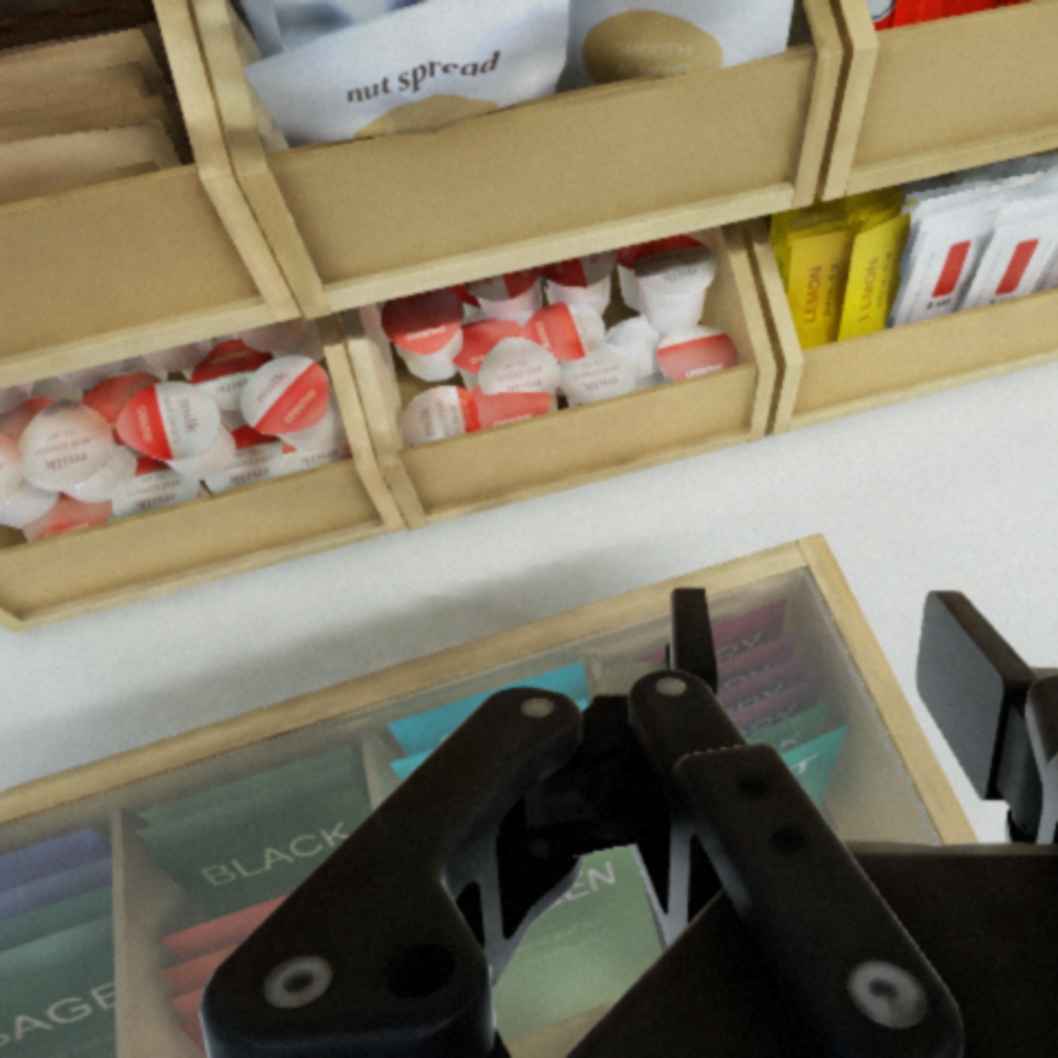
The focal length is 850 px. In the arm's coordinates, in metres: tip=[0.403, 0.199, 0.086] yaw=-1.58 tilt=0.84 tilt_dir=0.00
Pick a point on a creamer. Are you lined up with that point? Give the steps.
Creamer: at (65, 426)
Where the gripper would land if lowered straight down: (765, 728)
Gap right in the image ≈ -0.251 m
Gap up in the image ≈ 0.120 m
Image right, in the arm's axes = (cos(yaw), sin(yaw)) = (cos(-1.58), sin(-1.58)) = (-0.009, -1.000)
Image up, in the arm's axes = (-sin(yaw), cos(yaw)) = (1.000, -0.009)
Move = gap right × image right + gap up × image up = -0.251 × (-0.009, -1.000) + 0.120 × (1.000, -0.009) = (0.122, 0.250) m
New position = tip + move = (0.403, 0.199) + (0.122, 0.250) = (0.525, 0.449) m
Length of the move = √(0.122² + 0.250²) = 0.278 m
Lined up (within 0.02 m)? 0.278 ≥ 0.02, so no
